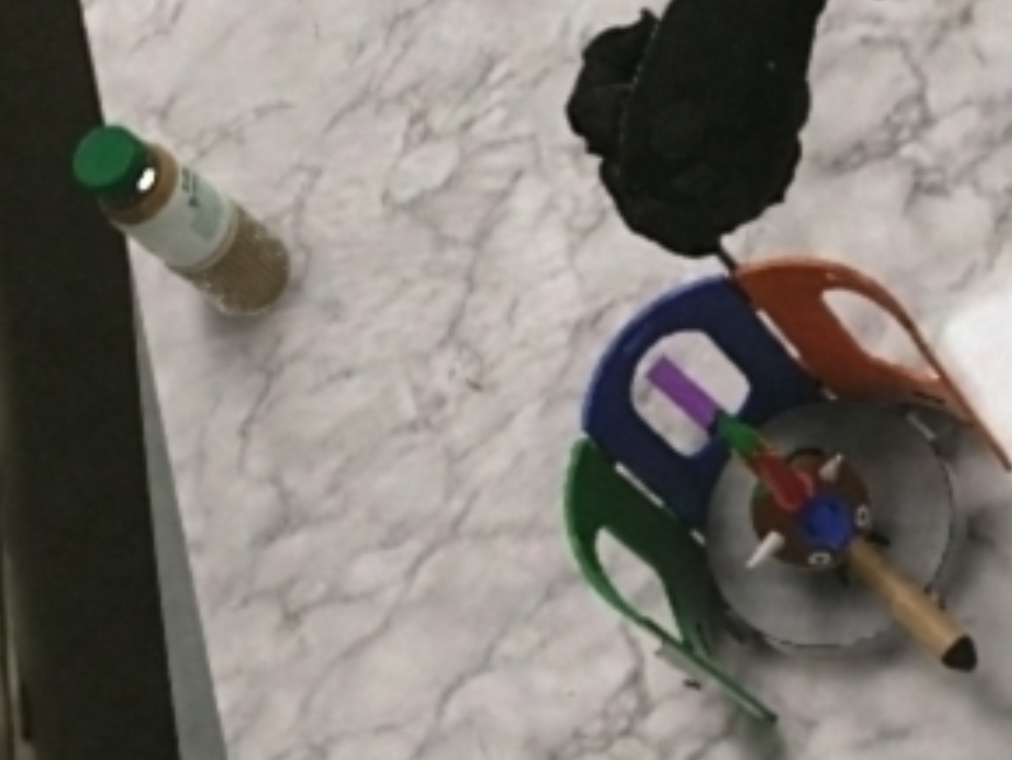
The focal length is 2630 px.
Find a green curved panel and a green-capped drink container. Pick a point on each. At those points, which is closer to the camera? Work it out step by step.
Green curved panel: pixel (600, 481), depth ≈ 123.8 cm
Green-capped drink container: pixel (211, 257), depth ≈ 149.1 cm
Compare the depths: 123.8 < 149.1
Closer to the camera: green curved panel
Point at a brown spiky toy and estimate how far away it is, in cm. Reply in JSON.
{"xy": [831, 485], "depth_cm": 126.2}
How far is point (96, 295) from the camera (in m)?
1.99
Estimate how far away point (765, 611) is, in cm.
132.1
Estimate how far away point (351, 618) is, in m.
1.45
